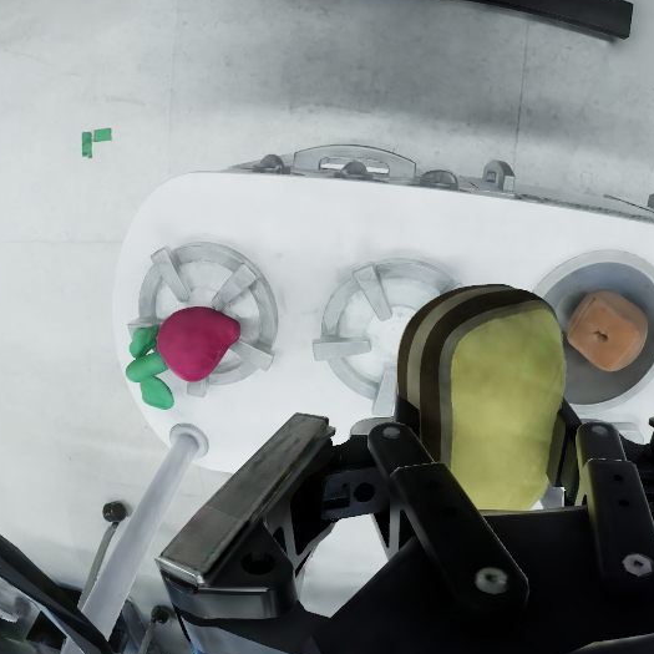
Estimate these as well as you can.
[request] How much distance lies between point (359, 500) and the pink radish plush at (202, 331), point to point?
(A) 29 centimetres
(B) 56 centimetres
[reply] A
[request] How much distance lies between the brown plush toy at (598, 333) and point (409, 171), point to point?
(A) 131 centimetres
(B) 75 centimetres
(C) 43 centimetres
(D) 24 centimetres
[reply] D
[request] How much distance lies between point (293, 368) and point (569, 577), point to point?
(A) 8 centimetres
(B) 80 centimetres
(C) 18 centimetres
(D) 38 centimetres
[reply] D
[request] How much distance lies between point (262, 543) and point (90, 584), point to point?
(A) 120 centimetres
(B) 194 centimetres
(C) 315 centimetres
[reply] A
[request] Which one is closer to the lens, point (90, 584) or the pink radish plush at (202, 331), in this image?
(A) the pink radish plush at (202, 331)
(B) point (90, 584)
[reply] A
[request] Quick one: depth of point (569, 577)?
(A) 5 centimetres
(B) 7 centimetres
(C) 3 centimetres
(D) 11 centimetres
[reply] B
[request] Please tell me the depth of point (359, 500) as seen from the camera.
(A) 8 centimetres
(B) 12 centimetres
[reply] B
